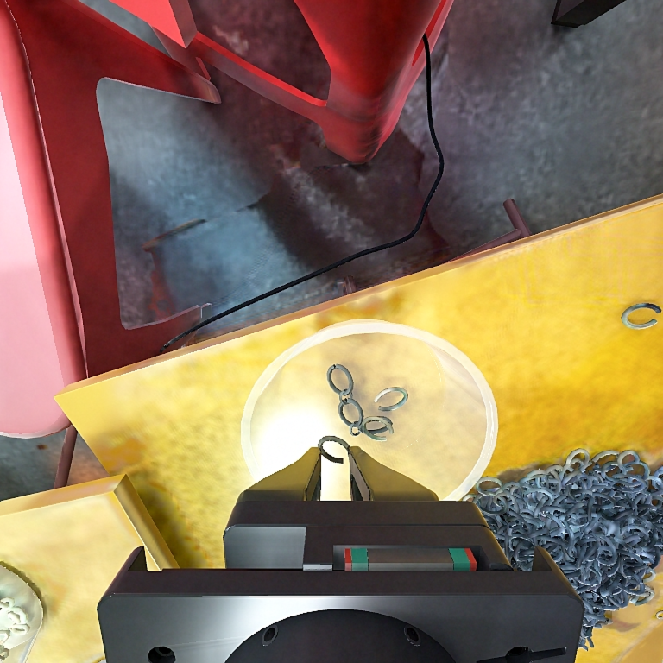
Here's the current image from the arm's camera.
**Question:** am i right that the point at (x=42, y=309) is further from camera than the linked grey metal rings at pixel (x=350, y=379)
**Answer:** yes

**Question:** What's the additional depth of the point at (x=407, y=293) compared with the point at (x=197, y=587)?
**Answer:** about 108 mm

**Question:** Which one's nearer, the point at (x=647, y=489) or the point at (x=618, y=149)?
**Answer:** the point at (x=647, y=489)

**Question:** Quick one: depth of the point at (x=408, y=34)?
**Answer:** about 228 mm

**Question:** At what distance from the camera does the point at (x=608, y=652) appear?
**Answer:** about 304 mm

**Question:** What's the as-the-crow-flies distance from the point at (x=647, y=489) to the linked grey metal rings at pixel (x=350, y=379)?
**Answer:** about 213 mm

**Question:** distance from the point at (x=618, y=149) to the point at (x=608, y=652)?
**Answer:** about 693 mm

